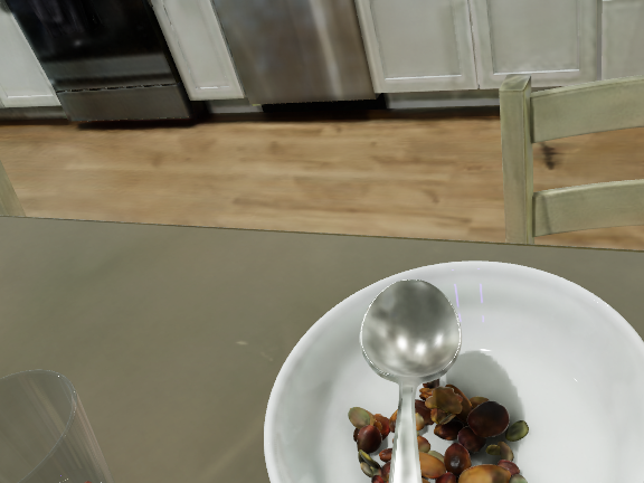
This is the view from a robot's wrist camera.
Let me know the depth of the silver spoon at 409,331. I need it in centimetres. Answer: 26.3 cm
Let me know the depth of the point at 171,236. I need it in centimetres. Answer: 55.6 cm
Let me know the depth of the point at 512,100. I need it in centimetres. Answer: 54.3 cm
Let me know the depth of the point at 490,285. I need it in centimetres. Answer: 32.2 cm
